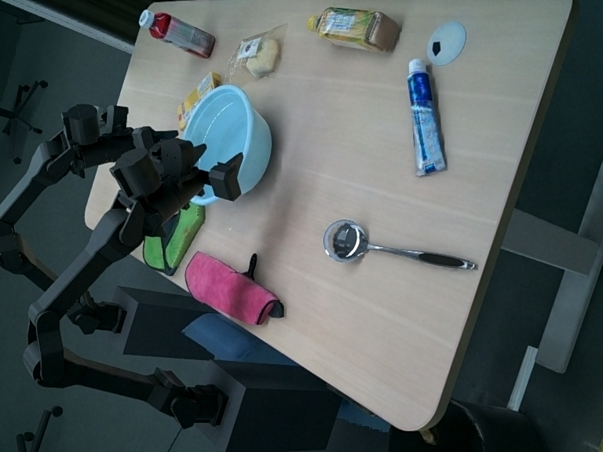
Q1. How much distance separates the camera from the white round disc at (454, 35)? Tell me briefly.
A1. I'd estimate 1.04 m.

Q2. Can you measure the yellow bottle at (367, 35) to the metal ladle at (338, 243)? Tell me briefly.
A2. The distance is about 0.36 m.

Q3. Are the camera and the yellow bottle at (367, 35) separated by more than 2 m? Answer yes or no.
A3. no

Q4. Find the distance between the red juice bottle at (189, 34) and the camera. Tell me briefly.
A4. Depth: 1.55 m.

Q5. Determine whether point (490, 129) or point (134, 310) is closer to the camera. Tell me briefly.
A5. Point (490, 129) is closest.

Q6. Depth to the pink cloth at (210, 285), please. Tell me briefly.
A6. Around 1.37 m.

